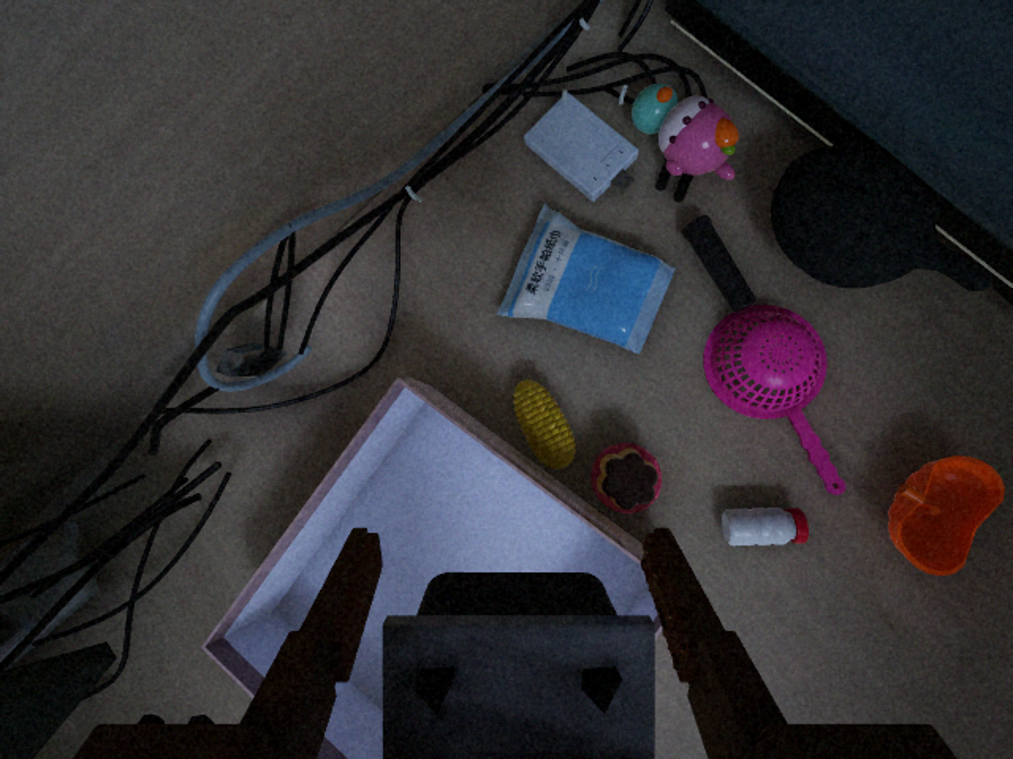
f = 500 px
**Question:** Tell me the actual length of the blue tissue pack. [inches]
**Answer:** 3.9

**Question:** Which one is less deep in the scene, the orange plastic toy at (944, 532) or the small white box at (559, 136)?
**Answer:** orange plastic toy

**Question:** Teleop here, how wide is the small white box at (559, 136) so I can set the jaws? [inches]
**Answer:** 1.9

**Question:** What's your best estimate of how long the small white box at (559, 136) is? [inches]
**Answer:** 3.3

**Question:** how wide would u say the blue tissue pack is
[inches]
**Answer:** 2.5

**Question:** The orange plastic toy at (944, 532) — real length? [inches]
**Answer:** 2.7

